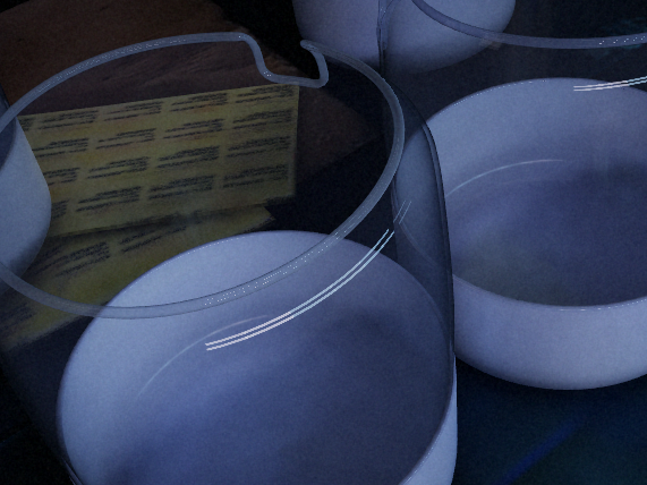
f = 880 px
Measured from the camera, the clear white container at 248,237 is forty-five centimetres away.
Of the two, point 350,37 and point 22,411, the farther is point 350,37.
As the crow flies, point 248,27 to the clear white container at 248,237 is thirty-four centimetres.
